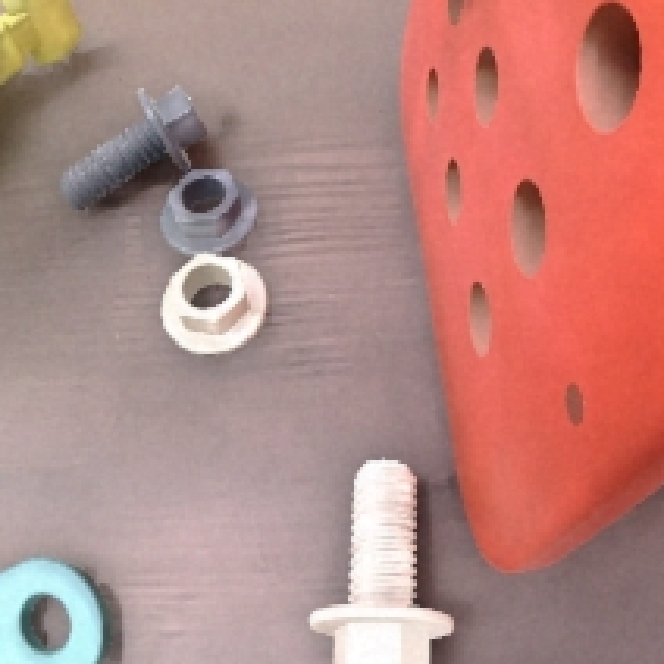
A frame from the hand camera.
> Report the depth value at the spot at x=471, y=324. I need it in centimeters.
Its depth is about 13.0 centimetres.
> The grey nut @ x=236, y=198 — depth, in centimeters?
Looks like 17.8 centimetres.
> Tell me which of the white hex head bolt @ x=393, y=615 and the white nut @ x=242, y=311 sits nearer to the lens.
Closer: the white hex head bolt
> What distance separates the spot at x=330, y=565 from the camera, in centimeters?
I'd estimate 14.3 centimetres.
